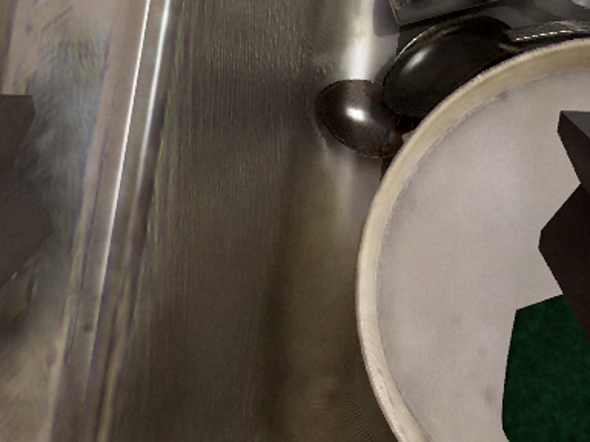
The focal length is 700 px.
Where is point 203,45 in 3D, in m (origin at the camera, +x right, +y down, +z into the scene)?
(-0.023, -0.044, 0.174)

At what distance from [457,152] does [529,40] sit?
96 mm

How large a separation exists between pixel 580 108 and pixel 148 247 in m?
0.155

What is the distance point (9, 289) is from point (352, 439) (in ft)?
0.584

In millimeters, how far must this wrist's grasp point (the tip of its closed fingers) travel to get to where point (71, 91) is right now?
65

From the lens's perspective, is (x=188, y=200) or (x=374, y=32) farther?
(x=374, y=32)

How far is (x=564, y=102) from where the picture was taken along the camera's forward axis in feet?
0.756

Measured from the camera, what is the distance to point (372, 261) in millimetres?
224

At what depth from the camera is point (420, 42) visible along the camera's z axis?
11.68 inches

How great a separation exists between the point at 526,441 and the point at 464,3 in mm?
176

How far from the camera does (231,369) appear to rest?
0.760 feet

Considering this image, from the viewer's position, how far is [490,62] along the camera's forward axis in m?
0.292

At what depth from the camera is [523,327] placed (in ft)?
0.747

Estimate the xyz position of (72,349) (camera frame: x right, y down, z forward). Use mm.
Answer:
(-46, 27, 147)

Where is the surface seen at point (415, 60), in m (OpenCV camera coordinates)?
(0.052, -0.069, 0.297)

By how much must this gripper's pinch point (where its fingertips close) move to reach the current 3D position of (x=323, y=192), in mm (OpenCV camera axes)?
(11, -1, 182)

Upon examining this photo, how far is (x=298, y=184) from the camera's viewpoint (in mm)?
283

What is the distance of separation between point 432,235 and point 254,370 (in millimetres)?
85

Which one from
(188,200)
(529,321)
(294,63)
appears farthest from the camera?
(294,63)

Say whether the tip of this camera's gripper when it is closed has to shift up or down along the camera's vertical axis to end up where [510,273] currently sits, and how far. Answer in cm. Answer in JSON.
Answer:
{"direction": "down", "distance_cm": 2.9}

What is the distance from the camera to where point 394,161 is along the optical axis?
21.8cm

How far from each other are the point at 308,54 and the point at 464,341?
131 mm

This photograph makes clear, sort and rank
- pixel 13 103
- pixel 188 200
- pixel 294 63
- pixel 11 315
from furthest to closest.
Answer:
pixel 294 63 → pixel 188 200 → pixel 11 315 → pixel 13 103

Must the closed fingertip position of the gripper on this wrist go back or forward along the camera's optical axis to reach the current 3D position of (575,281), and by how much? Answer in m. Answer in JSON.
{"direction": "back", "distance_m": 0.024}

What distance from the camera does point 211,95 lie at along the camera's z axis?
7.21 inches

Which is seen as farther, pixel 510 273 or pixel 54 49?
pixel 510 273

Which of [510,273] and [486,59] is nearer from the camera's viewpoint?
[510,273]
